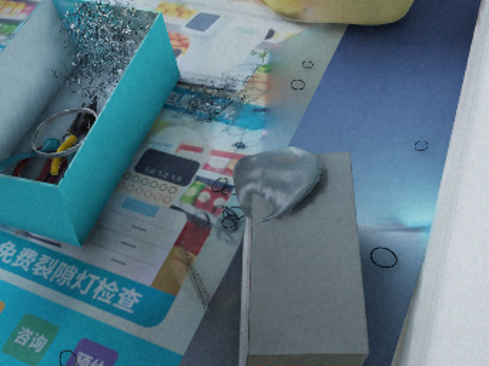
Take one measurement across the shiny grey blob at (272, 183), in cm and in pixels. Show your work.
Real size ≈ 7.4 cm
Edges: (235, 193), (320, 172)
Size in the image = √((320 - 235)² + (193 - 172)²) = 88 px
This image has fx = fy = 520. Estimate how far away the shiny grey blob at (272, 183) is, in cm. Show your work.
Distance from the camera = focal length · real size / size in the image = 520 · 7.4 / 88 = 43.7 cm
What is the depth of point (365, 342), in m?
0.361
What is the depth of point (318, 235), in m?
0.410
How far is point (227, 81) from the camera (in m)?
0.680
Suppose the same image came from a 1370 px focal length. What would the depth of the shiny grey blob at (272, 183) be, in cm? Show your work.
Distance from the camera = focal length · real size / size in the image = 1370 · 7.4 / 88 = 115.2 cm
